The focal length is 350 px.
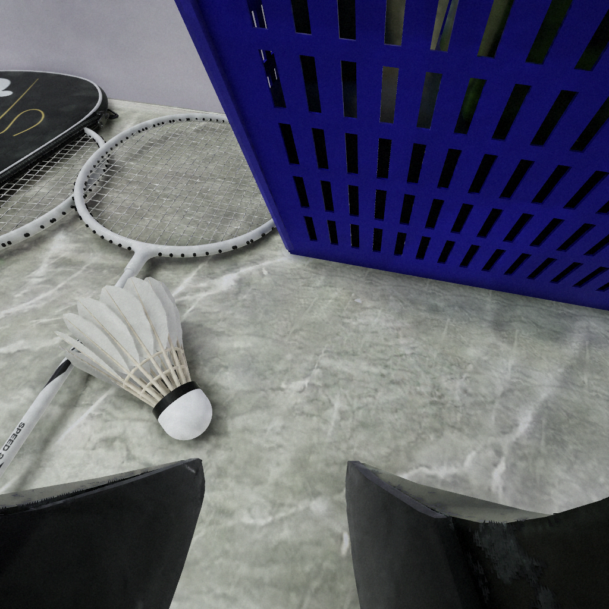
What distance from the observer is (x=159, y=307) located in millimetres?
192

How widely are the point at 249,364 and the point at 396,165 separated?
14.9 cm

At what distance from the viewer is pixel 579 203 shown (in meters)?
0.194

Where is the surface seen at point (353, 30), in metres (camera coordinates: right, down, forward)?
(0.029, -0.164, 0.206)

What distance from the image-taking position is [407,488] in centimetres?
5.8

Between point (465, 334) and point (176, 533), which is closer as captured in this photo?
point (176, 533)

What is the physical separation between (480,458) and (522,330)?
0.360ft

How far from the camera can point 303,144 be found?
0.645 feet

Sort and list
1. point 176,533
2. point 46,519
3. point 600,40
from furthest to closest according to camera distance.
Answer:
point 600,40 → point 176,533 → point 46,519

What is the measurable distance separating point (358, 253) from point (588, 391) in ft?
0.588

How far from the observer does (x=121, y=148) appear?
0.389m

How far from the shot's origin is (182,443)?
0.190 metres

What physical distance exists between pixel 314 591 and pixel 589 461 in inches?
6.60

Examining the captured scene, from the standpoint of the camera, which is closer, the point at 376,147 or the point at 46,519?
the point at 46,519

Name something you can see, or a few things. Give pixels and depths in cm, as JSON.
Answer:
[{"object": "badminton racket", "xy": [145, 248], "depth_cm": 26.3}, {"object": "blue basket", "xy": [239, 69], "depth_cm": 16.7}]

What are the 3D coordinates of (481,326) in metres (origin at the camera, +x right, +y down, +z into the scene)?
(0.131, 0.016, 0.255)

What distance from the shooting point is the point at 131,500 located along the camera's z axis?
0.199 ft

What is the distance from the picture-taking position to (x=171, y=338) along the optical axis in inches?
7.62
